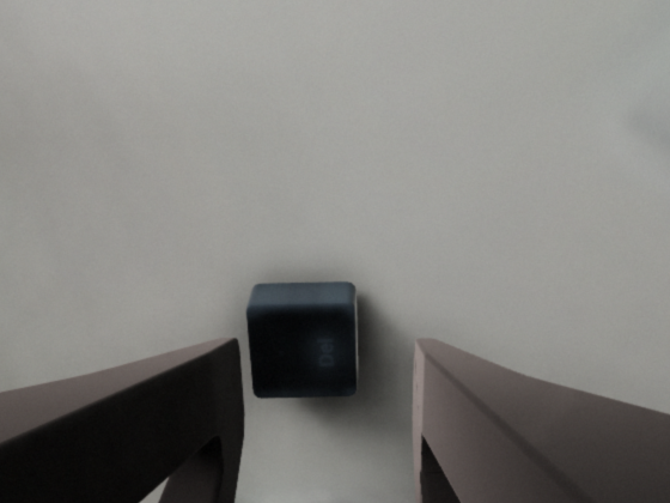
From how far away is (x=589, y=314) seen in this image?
0.376ft

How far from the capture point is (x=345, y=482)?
0.127 m

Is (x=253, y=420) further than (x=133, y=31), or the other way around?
(x=253, y=420)

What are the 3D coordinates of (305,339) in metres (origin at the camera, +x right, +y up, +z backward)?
(-0.004, -0.013, -0.107)

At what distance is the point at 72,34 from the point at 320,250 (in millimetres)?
45

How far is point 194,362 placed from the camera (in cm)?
7.4

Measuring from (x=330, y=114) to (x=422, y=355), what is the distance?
0.041 meters

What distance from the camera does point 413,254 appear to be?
0.366 ft

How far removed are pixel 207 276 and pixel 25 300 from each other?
1.13 inches

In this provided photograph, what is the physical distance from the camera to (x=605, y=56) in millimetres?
101

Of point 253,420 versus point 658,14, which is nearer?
point 658,14

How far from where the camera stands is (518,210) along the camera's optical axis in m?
0.109

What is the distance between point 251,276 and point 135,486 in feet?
0.188

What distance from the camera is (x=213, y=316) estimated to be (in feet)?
0.381

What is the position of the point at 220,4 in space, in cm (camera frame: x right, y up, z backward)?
(-1.5, 3.3, -10.0)

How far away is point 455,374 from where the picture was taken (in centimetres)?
6.3
